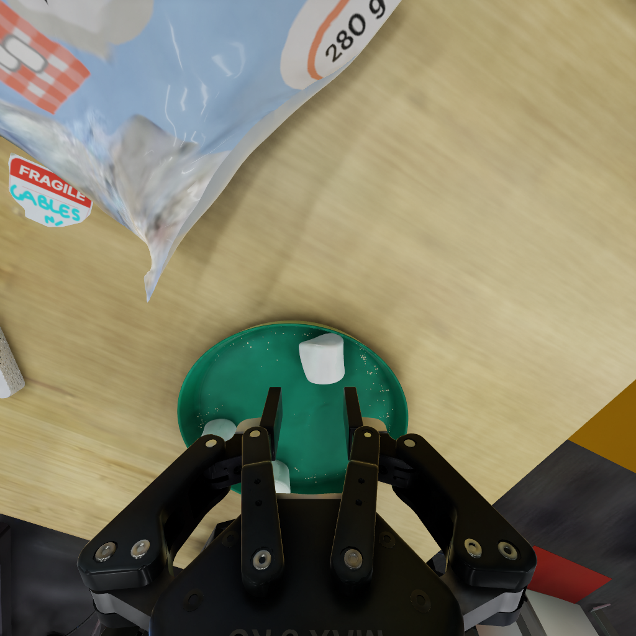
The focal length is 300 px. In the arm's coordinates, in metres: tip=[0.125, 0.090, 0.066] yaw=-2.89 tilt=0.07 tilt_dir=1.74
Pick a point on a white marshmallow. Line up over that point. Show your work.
White marshmallow: pixel (323, 362)
Going straight down, the gripper lands at: (313, 377)
Gap right in the picture ≈ 0.007 m
Gap up in the picture ≈ 0.012 m
Picture right, in the arm's axes = (cos(yaw), sin(yaw)) = (cos(-2.89), sin(-2.89)) = (-0.969, -0.249)
Picture up, in the arm's axes = (-sin(yaw), cos(yaw)) = (0.249, -0.969)
Move = gap right × picture right + gap up × picture up = 0.007 × (-0.969, -0.249) + 0.012 × (0.249, -0.969) = (-0.004, -0.013) m
Target = tip + move = (0.125, 0.090) + (-0.004, -0.013) = (0.121, 0.077) m
Distance to move = √((-0.004)² + (-0.013)²) = 0.014 m
Lined up before the move (within 0.02 m)? 0.014 < 0.02, so yes
